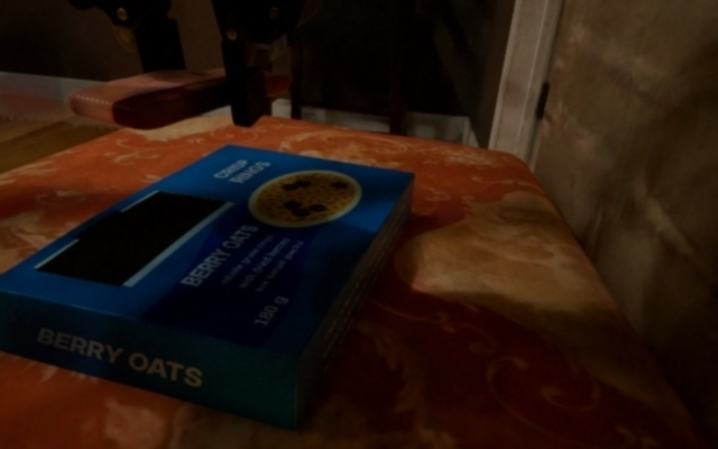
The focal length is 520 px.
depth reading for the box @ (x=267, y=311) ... 19 cm
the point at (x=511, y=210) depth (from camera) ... 37 cm
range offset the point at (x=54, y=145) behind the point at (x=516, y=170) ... 133 cm
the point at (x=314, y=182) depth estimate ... 31 cm
